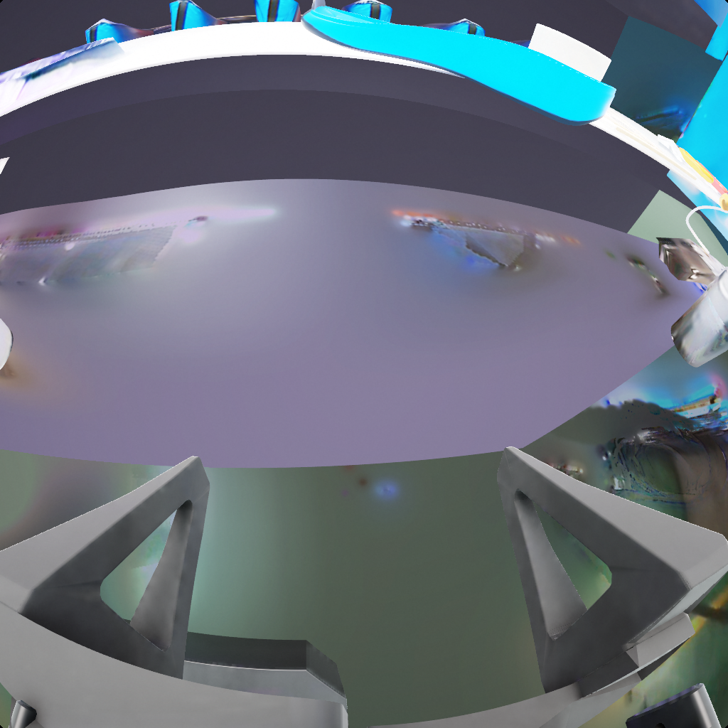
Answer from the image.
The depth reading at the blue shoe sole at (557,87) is 14 cm.
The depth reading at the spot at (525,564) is 9 cm.
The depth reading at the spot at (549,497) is 8 cm.
